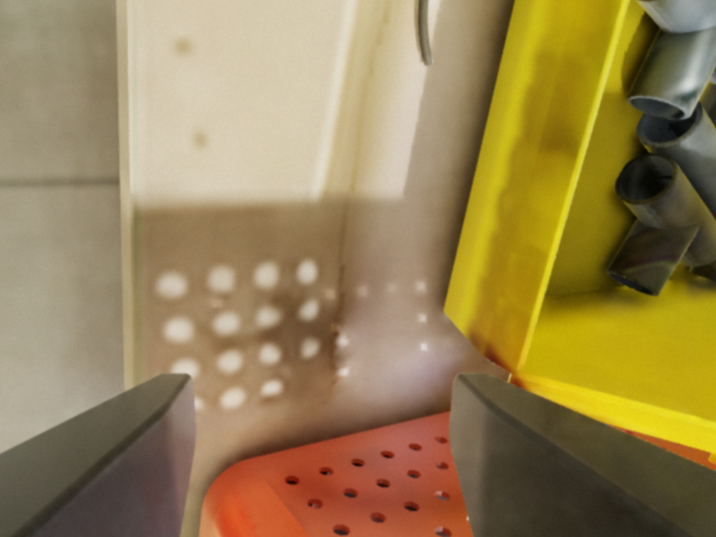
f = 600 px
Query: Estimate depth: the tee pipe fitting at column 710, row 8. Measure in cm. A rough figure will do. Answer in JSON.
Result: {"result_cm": 20}
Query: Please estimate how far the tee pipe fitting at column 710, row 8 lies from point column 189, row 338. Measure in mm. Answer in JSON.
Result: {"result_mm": 191}
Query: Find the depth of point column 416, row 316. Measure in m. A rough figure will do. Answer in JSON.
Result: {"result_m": 0.20}
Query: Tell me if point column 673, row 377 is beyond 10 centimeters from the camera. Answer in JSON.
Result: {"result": true}
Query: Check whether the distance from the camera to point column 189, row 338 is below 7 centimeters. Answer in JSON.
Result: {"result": false}
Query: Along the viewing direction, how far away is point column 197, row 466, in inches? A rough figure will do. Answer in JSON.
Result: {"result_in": 7}
